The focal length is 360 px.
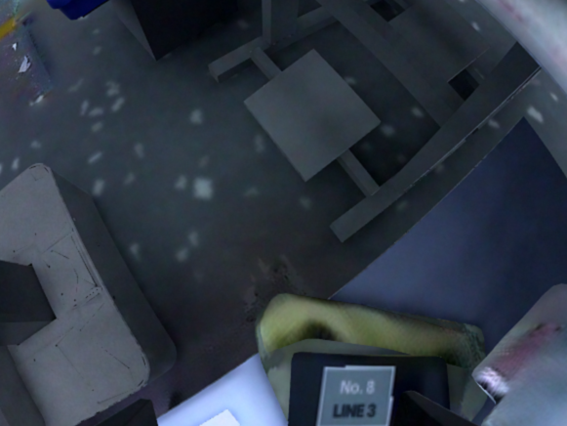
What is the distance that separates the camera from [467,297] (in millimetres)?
324

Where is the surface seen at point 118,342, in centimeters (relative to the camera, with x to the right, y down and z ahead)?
(-28.4, 22.8, 55.0)

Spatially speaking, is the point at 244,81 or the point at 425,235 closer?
the point at 425,235

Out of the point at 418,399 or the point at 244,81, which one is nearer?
the point at 418,399

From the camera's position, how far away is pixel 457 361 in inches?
11.32

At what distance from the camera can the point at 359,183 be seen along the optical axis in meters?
0.831

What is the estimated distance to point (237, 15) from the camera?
100.0cm

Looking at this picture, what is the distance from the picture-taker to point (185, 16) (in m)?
0.876

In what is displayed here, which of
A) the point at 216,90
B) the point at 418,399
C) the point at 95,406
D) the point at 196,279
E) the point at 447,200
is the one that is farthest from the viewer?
the point at 216,90

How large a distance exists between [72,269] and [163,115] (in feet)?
1.648

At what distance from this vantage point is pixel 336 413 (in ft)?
0.914

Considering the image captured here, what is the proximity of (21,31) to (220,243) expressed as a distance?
3.746 ft

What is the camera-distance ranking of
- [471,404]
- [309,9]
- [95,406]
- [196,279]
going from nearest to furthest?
[471,404] < [95,406] < [196,279] < [309,9]

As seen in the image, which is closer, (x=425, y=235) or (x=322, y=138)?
(x=425, y=235)

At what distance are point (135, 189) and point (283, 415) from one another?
72.2 cm

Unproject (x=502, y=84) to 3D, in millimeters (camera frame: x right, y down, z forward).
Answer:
(291, -164, 390)

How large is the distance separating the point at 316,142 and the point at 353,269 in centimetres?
31.3

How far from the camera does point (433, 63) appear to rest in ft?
3.043

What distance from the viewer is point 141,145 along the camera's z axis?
34.88 inches

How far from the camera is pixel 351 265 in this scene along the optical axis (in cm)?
83.5

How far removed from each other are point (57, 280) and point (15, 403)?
0.254 metres

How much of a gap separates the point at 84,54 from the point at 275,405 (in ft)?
3.755

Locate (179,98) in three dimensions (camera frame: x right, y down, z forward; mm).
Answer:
(-288, -315, 922)
